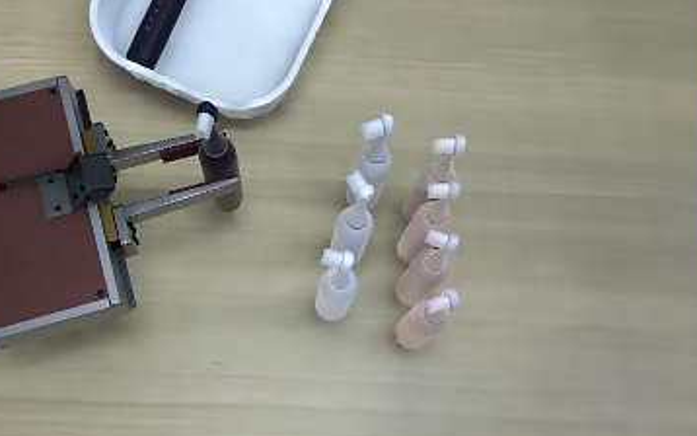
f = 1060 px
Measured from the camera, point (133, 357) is 784 mm away.
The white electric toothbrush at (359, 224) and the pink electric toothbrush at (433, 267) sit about 53 mm from each other.
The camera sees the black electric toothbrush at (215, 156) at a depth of 643 mm.
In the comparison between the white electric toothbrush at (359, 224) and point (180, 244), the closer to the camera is the white electric toothbrush at (359, 224).
